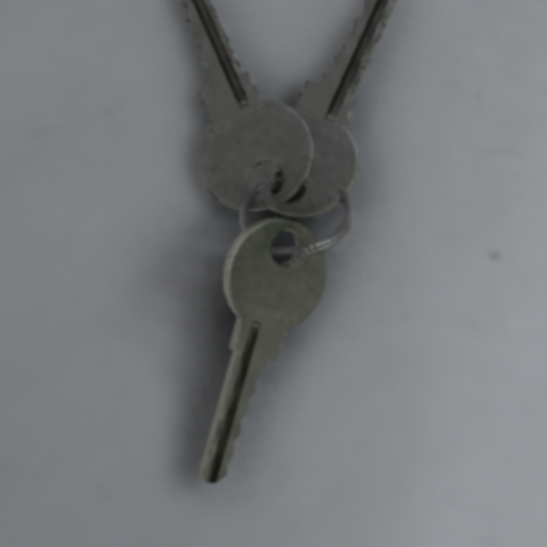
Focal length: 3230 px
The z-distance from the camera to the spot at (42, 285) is 0.541 m.
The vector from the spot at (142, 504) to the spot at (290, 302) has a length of 0.041 m.
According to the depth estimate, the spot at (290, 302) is 0.533 m from the camera.
